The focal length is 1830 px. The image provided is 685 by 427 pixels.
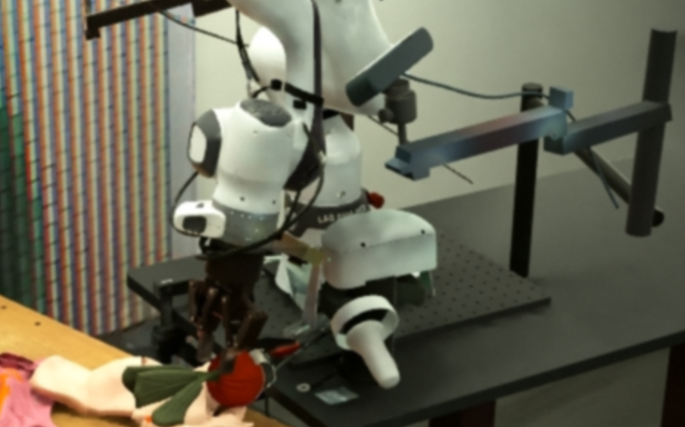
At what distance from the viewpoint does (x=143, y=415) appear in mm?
2407

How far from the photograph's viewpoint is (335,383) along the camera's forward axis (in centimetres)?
254.1

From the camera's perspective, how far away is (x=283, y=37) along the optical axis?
7.858 ft

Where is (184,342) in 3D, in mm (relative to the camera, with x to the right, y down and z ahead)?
(-239, 195, 2759)

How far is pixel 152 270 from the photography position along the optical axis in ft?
9.409

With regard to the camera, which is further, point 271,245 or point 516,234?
point 516,234

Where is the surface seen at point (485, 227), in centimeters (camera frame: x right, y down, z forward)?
(24.1, 2.4, 308.6)

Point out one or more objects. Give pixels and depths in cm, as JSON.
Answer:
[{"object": "headset", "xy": [343, 261], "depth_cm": 247.0}, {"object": "controller", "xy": [364, 337], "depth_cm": 246.0}]

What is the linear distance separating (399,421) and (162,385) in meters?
0.336

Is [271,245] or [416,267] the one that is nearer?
[271,245]

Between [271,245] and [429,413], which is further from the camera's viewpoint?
[429,413]

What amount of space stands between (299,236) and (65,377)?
0.417 meters

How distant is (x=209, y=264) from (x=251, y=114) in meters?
0.206

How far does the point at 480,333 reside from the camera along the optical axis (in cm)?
270.8

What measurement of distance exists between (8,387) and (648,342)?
0.947 meters

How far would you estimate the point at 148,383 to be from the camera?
2.350 metres

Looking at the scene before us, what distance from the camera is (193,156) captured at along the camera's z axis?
2.375m

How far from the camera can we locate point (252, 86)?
2.569m
